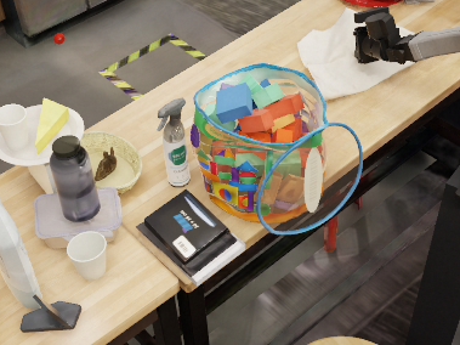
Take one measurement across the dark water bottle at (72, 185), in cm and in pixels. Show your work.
Actual size ≈ 9.1 cm
Edges: (55, 190), (94, 180)
Size in the image = √((94 − 55)² + (190 − 180)²) = 40 px
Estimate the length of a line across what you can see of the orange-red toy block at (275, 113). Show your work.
Actual size ≈ 16.2 cm
Edges: (240, 128), (302, 102)
Size in the image = √((302 − 240)² + (128 − 102)²) = 67 px
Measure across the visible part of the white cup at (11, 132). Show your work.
Actual size ≈ 11.1 cm
Edges: (9, 104), (13, 150)
Size in the image = √((13 − 9)² + (150 − 104)²) = 46 px
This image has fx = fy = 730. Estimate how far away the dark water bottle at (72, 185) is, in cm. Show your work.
Distance = focal length × actual size / size in the image = 730 × 9.1 / 40 = 166.1 cm
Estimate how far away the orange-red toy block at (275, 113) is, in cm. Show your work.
Distance = focal length × actual size / size in the image = 730 × 16.2 / 67 = 176.5 cm
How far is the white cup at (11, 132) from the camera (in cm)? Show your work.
Distance = focal length × actual size / size in the image = 730 × 11.1 / 46 = 176.2 cm
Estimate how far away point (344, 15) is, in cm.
220.9
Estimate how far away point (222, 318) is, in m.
2.756
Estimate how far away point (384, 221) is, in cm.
302.3
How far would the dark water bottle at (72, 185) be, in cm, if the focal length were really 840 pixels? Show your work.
Distance = focal length × actual size / size in the image = 840 × 9.1 / 40 = 191.1 cm
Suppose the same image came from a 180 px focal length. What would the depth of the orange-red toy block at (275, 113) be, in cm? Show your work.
Distance = focal length × actual size / size in the image = 180 × 16.2 / 67 = 43.5 cm
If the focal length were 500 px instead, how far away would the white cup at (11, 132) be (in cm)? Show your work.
Distance = focal length × actual size / size in the image = 500 × 11.1 / 46 = 120.7 cm
